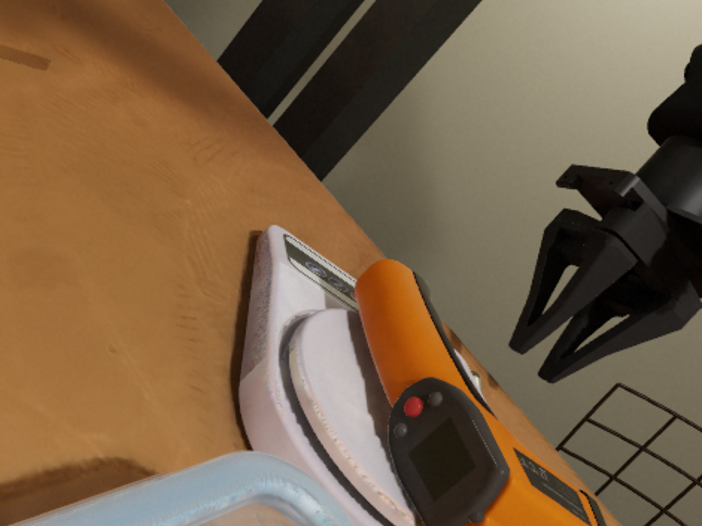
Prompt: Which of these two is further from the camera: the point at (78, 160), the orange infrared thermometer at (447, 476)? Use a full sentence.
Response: Looking at the point at (78, 160) and the orange infrared thermometer at (447, 476), the one further back is the point at (78, 160).

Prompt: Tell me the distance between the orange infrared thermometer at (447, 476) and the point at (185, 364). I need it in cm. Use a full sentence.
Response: The distance separating the orange infrared thermometer at (447, 476) and the point at (185, 364) is roughly 11.4 centimetres.

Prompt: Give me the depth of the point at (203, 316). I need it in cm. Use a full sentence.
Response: The camera depth at the point at (203, 316) is 41.4 centimetres.

